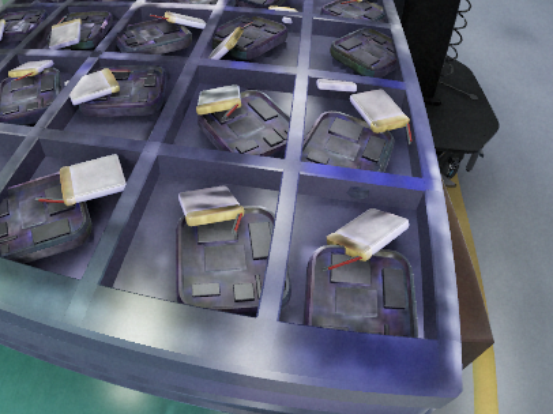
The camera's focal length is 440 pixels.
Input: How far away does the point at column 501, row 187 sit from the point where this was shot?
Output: about 1312 mm
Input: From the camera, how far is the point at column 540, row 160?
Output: about 1415 mm
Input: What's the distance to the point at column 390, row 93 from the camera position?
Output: about 216 mm
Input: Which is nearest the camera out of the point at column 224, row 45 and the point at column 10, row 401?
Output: the point at column 10, row 401
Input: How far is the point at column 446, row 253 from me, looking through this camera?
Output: about 149 mm
